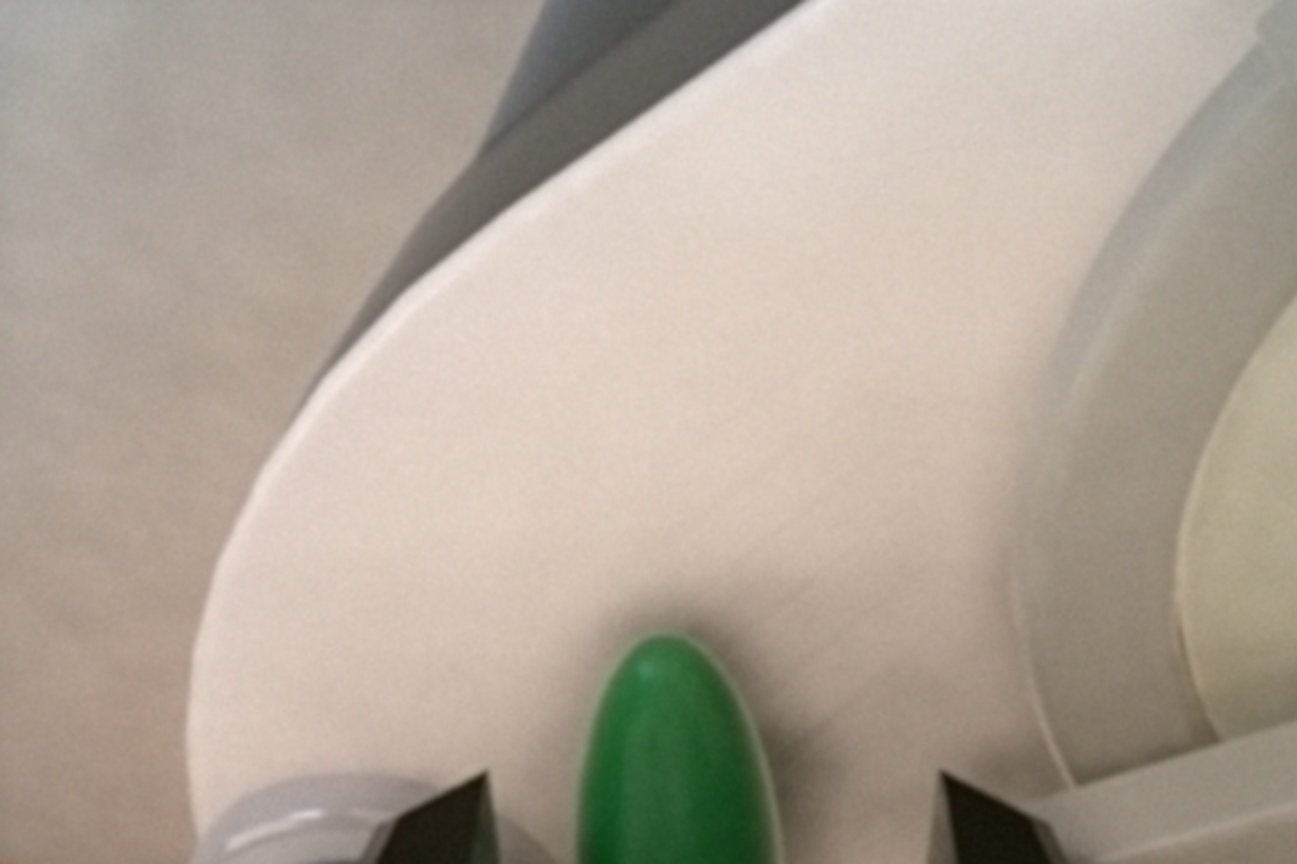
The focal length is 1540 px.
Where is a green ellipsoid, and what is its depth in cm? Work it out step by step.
Location: (672, 714)
Endpoints: (574, 850), (780, 850)
Size in the image = 780 − 574 = 206 px
True size ≈ 1.9 cm
Depth = focal length × true size / size in the image = 1540 × 1.9 / 206 = 14.2 cm
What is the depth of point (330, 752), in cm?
15.5
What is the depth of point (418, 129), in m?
0.75
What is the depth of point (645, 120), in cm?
11.4
